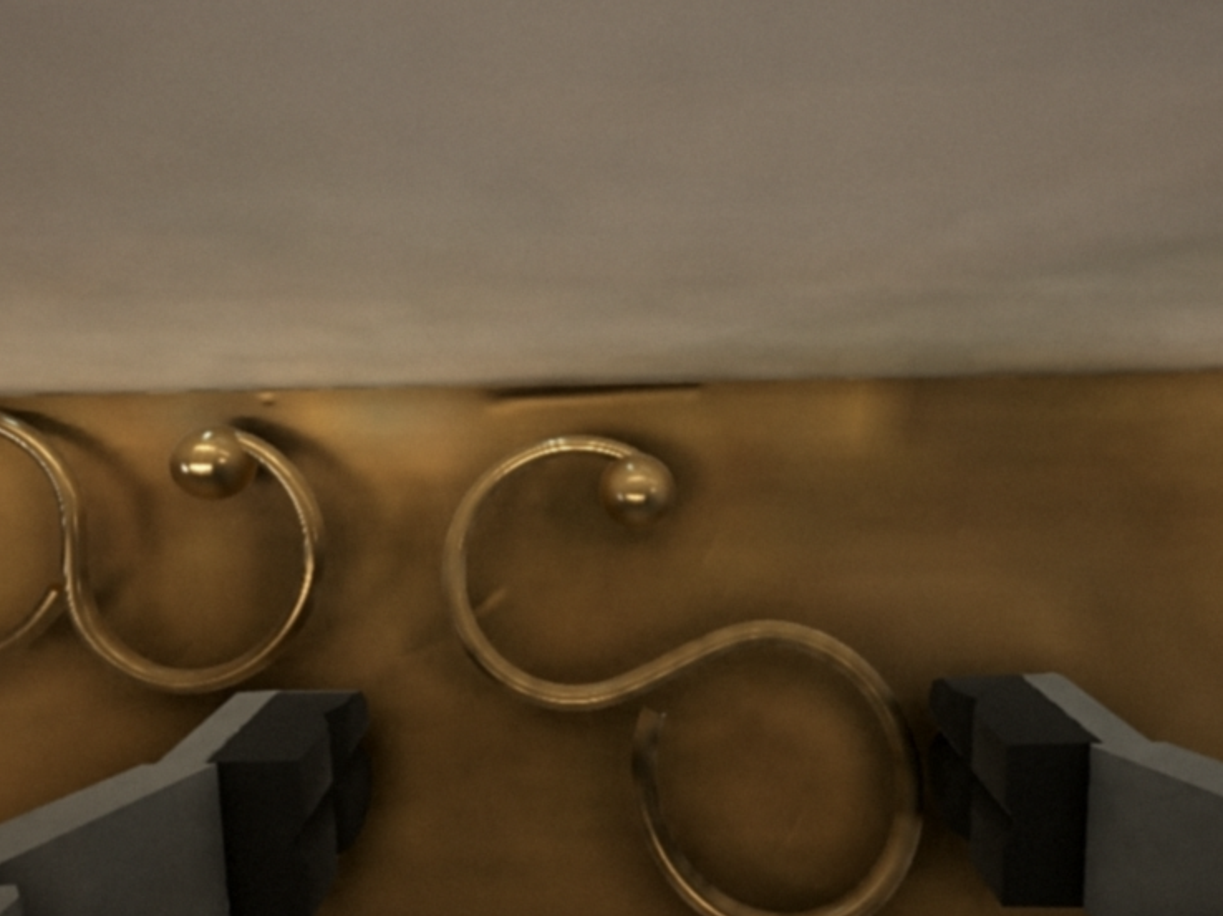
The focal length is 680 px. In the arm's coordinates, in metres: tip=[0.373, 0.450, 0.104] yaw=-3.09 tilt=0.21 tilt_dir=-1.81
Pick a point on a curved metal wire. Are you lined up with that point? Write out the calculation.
Curved metal wire: pixel (219, 449)
Where the gripper would land: (646, 719)
Offset right in the picture ≈ -0.056 m
Offset up in the picture ≈ 0.038 m
Picture right, in the arm's axes = (cos(yaw), sin(yaw)) = (cos(-3.09), sin(-3.09)) = (-0.999, -0.052)
Picture up, in the arm's axes = (-sin(yaw), cos(yaw)) = (0.052, -0.999)
Move = offset right × picture right + offset up × picture up = -0.056 × (-0.999, -0.052) + 0.038 × (0.052, -0.999) = (0.058, -0.035) m
Goal = tip + move = (0.373, 0.450) + (0.058, -0.035) = (0.431, 0.415) m
Length of the move = √(0.058² + (-0.035)²) = 0.068 m
Lined up (within 0.02 m)? 0.068 ≥ 0.02, so no
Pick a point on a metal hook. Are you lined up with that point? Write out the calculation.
Metal hook: pixel (635, 481)
Where the gripper would land: (646, 719)
Offset right in the picture ≈ -0.001 m
Offset up in the picture ≈ 0.032 m
Picture right, in the arm's axes = (cos(yaw), sin(yaw)) = (cos(-3.09), sin(-3.09)) = (-0.999, -0.052)
Picture up, in the arm's axes = (-sin(yaw), cos(yaw)) = (0.052, -0.999)
Move = offset right × picture right + offset up × picture up = -0.001 × (-0.999, -0.052) + 0.032 × (0.052, -0.999) = (0.003, -0.032) m
Goal = tip + move = (0.373, 0.450) + (0.003, -0.032) = (0.376, 0.418) m
Length of the move = √(0.003² + (-0.032)²) = 0.032 m
Lined up (within 0.02 m)? 0.032 ≥ 0.02, so no
